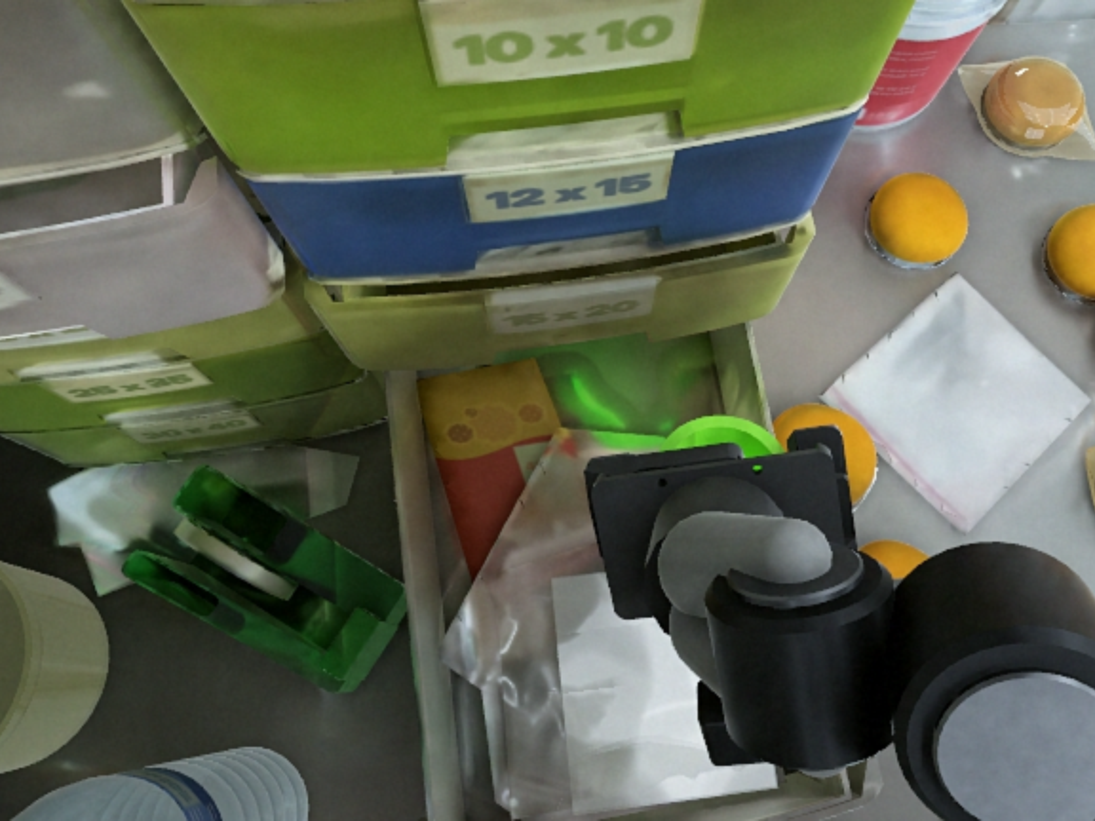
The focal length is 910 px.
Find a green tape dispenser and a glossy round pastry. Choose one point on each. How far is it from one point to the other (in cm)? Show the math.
Green tape dispenser: pixel (293, 597), depth ~ 66.3 cm
Glossy round pastry: pixel (1033, 103), depth ~ 79.1 cm
Gap in the image plane ~ 71.6 cm
Depth gap = 79.1 - 66.3 = 12.8 cm
Distance = sqrt(gap in the image plane**2 + depth gap**2) = sqrt(71.6**2 + 12.8**2) = 72.7 cm
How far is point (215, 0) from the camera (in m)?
0.26
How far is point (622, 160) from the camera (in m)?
0.36
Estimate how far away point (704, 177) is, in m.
0.39
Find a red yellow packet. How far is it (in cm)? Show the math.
Location: (483, 411)
Edges: (443, 481), (543, 451)
Span in pixels = sqrt((543 - 443)**2 + (481 - 451)**2) = 104 px
Real span ~ 6.8 cm
Depth = focal length * real span / span in pixels = 910 * 6.8 / 104 = 59.5 cm
